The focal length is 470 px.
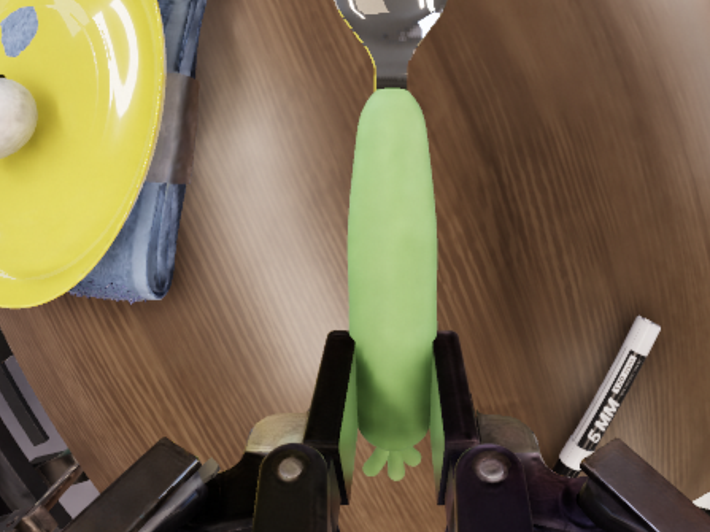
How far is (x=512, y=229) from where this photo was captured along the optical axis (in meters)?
0.201

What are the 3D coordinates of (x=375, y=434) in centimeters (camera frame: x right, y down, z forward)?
(0.5, 4.0, 10.7)

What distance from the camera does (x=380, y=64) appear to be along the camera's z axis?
10.3cm

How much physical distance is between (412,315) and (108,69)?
16.6 cm

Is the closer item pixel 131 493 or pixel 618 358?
pixel 131 493

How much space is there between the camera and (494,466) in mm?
70

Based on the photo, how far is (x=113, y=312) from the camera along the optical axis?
0.731 ft

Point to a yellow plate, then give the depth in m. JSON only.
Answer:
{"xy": [65, 186], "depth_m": 0.180}

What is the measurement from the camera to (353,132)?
7.73 inches

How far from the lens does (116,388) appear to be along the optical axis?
23.3 centimetres

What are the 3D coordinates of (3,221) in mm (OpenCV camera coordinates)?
(-175, -23, 187)

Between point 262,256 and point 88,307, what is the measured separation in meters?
0.106

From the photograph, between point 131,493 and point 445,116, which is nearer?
point 131,493

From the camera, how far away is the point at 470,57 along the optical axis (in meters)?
0.186

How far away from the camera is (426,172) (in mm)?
101

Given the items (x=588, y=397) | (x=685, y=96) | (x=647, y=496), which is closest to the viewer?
(x=647, y=496)

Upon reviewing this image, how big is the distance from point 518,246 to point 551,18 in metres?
0.108

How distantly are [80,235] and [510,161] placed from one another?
0.641 feet
